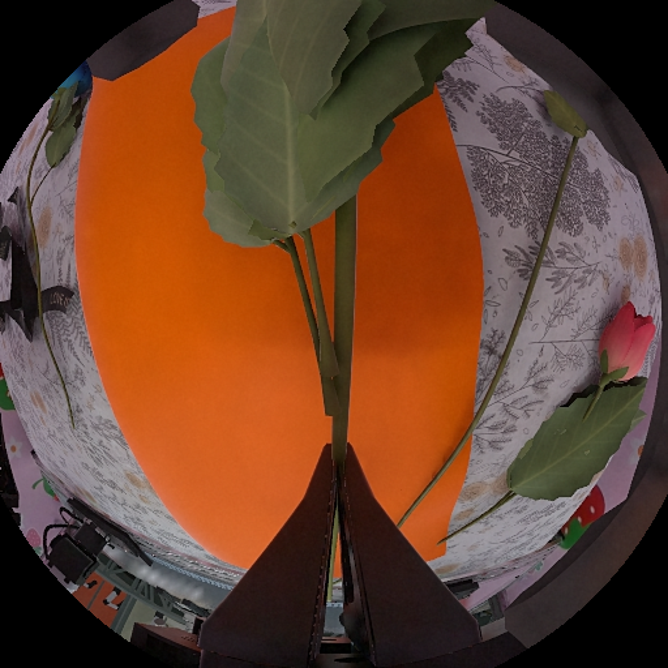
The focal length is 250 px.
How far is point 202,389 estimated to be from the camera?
136 mm

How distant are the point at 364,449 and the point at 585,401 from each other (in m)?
0.193

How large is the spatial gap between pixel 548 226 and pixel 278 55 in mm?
160

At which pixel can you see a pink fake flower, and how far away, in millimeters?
(523, 309), 118 millimeters

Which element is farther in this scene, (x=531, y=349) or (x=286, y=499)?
(x=286, y=499)

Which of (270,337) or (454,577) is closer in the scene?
(270,337)

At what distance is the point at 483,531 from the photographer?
0.198m

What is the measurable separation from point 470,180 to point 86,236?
0.835ft

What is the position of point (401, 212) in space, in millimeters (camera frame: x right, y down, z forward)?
(33, -60, 114)

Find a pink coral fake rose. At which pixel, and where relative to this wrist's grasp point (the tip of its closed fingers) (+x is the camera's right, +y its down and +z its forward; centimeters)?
[609,414], offset (23.3, 2.0, 2.3)

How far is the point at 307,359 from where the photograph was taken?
13.1 cm

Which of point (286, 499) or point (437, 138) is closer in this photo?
point (437, 138)

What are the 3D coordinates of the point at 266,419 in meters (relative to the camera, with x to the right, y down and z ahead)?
(-0.040, 0.051, 0.142)

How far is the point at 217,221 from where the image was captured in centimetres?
6.7

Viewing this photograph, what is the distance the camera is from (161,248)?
0.115 metres

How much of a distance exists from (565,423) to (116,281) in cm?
35.4

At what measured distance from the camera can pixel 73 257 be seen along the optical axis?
13.2 cm

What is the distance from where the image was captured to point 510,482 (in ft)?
0.536

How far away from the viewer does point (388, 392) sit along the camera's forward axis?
0.139 meters
